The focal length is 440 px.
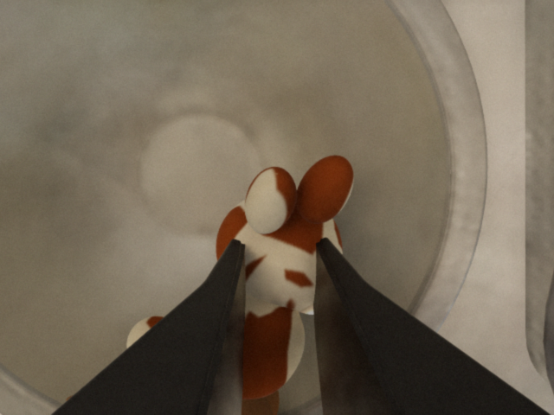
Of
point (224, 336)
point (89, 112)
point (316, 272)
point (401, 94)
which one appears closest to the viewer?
point (224, 336)

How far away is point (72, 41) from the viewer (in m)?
0.14

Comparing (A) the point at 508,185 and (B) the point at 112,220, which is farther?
(B) the point at 112,220

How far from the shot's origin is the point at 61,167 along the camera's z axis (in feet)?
0.50

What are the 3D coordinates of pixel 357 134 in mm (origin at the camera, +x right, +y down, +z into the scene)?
(27, -25, 151)

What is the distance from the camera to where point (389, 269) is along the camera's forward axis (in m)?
0.14

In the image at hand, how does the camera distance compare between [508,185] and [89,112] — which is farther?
[89,112]

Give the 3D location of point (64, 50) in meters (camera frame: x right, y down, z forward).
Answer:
(-0.067, -0.050, 0.136)

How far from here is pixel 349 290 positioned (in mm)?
83

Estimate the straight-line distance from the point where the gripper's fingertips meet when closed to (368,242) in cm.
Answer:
4.7

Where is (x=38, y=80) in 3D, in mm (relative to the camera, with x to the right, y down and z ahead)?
(-76, -40, 136)

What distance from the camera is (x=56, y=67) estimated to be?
5.44 inches

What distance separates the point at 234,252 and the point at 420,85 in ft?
0.23

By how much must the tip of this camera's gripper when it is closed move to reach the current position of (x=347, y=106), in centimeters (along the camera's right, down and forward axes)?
(2.3, -4.7, 3.5)

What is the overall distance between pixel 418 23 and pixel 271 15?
4.9 centimetres

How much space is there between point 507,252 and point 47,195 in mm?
149

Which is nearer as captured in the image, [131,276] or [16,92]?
[16,92]

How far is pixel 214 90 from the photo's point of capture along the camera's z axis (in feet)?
0.54

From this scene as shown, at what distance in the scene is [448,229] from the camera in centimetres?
12.2

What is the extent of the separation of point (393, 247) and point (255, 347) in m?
0.06

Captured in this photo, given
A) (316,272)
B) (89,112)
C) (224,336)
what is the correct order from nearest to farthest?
(224,336) → (316,272) → (89,112)

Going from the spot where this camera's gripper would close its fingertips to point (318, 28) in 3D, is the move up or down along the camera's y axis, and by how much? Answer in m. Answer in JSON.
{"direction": "up", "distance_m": 0.068}

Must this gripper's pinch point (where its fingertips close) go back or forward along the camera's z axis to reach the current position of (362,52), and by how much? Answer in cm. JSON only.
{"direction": "forward", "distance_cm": 1.8}

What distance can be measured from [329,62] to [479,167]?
0.189 feet

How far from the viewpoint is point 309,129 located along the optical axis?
16.3cm

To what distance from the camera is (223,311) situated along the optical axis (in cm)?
7.5

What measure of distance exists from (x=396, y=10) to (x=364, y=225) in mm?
70
